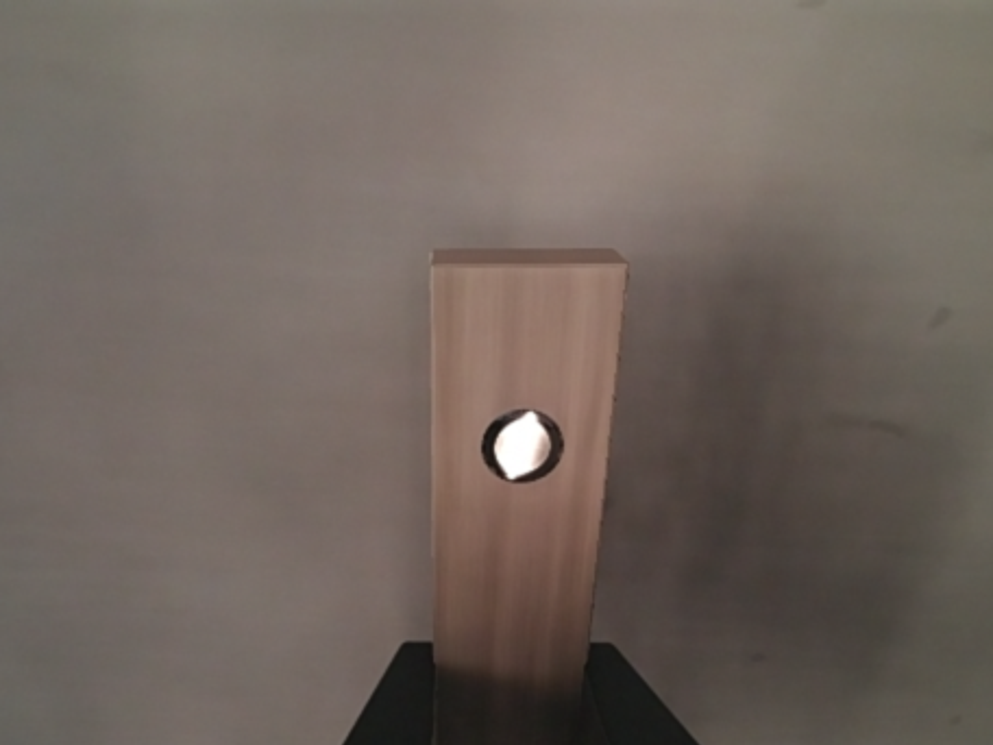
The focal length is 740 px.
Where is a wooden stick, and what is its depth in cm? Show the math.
Position in the image: (521, 513)
Edge pixels: (433, 559), (598, 559)
Apparent span = 598 - 433 = 165 px
True span: about 1.7 cm
Distance from the camera = focal length * true span / apparent span = 740 * 1.7 / 165 = 7.6 cm
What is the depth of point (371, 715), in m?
0.07
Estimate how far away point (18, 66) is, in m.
0.09
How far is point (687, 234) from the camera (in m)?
0.10
